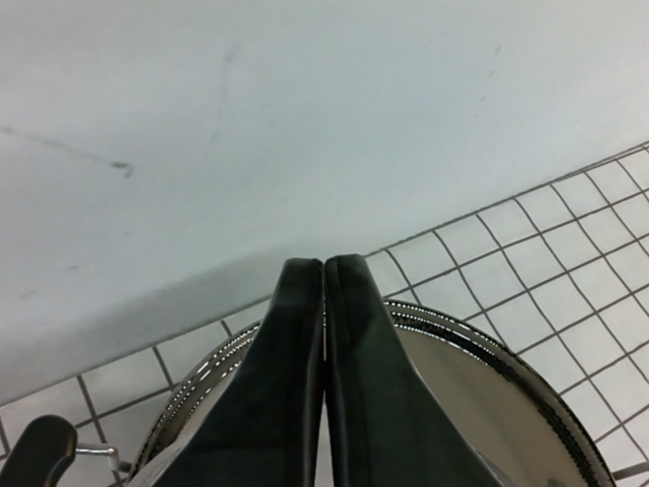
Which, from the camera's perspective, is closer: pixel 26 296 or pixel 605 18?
pixel 26 296

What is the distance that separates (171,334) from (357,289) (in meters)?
0.345

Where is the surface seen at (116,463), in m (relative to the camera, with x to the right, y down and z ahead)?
(-0.080, 0.085, 0.242)

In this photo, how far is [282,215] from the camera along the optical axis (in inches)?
13.97

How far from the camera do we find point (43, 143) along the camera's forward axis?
8.37 inches

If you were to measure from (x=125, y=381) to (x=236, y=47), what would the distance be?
24.0 cm

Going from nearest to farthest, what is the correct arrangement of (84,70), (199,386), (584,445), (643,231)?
(84,70), (199,386), (584,445), (643,231)

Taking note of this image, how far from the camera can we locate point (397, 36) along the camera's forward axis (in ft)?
0.881

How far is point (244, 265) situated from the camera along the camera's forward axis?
15.16 inches

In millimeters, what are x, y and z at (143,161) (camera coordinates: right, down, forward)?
(-71, -32, 249)

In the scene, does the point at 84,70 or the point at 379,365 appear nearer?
the point at 379,365

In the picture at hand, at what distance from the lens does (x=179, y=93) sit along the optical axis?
0.227m

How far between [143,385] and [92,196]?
6.80 inches

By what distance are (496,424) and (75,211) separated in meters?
0.242

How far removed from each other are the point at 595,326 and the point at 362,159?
0.278m

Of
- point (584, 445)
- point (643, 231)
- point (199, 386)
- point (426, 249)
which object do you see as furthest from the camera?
point (643, 231)

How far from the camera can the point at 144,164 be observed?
251mm

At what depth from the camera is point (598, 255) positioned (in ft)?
1.806

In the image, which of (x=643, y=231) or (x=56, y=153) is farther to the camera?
(x=643, y=231)

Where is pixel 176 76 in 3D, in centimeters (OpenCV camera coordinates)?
(-5.1, -5.8, 21.9)

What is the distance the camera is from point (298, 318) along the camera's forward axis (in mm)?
87

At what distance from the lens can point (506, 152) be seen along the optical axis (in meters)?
0.462

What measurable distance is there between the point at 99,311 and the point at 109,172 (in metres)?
0.118
